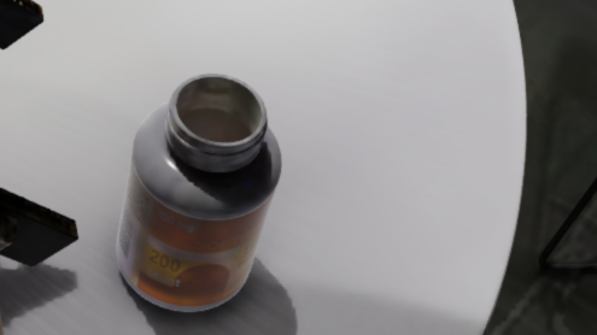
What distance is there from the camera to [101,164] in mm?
601

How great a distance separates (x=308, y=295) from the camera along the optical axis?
0.580m

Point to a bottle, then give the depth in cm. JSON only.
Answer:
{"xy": [167, 257], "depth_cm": 53.2}

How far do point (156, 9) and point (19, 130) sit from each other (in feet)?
0.331

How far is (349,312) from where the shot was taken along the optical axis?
0.579 meters

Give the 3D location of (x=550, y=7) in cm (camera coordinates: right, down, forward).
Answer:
(41.8, -26.5, 230.9)

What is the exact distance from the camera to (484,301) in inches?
23.48

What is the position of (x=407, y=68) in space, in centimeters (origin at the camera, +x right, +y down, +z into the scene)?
(5.2, -4.8, 67.5)

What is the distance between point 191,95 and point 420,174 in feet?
0.503

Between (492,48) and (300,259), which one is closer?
(300,259)

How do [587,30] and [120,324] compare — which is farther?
[587,30]

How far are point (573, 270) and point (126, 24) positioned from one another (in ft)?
4.673

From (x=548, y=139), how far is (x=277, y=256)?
1588 mm

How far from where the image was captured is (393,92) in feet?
2.177

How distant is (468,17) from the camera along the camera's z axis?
2.320 feet

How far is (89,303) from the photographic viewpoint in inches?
21.91

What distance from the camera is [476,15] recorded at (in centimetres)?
71.0

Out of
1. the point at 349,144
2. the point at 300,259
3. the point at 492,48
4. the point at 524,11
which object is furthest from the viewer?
the point at 524,11
